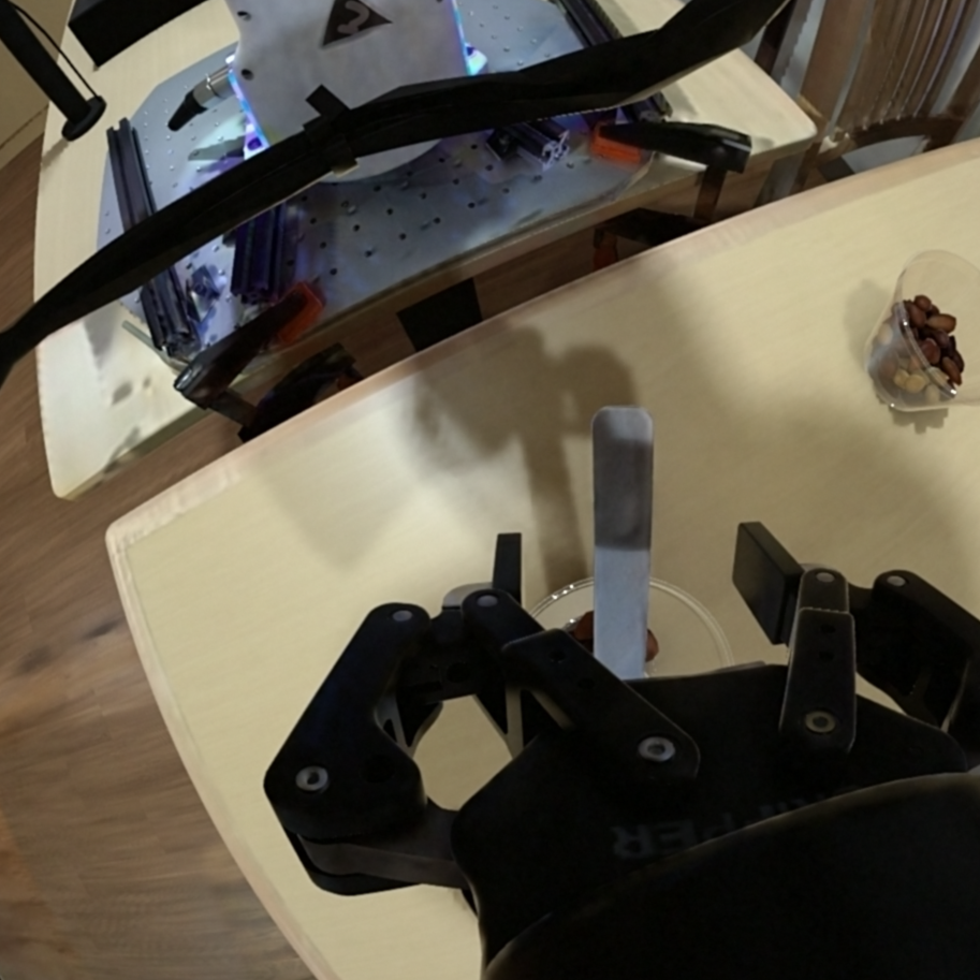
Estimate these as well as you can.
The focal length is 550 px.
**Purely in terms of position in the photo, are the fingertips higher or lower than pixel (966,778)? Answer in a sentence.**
In the photo, the fingertips appear higher than pixel (966,778).

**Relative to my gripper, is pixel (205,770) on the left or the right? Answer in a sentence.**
Relative to the end effector, pixel (205,770) falls on the left.

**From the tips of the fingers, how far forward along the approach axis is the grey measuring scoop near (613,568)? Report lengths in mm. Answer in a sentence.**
Looking down the gripper's axis, the fingertips are behind the grey measuring scoop near (613,568) by 11 millimeters.

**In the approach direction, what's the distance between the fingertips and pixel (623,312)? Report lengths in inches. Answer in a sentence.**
The forward offset of pixel (623,312) from the gripper's fingertips along the gripper's pointing direction is 5.6 inches.

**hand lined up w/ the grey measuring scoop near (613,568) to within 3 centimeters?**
yes

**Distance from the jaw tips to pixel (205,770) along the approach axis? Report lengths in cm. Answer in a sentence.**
To be level with pixel (205,770), the gripper must still advance 2.2 centimeters.

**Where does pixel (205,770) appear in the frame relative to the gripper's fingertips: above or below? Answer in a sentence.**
In the frame, pixel (205,770) is below the gripper's fingertips.

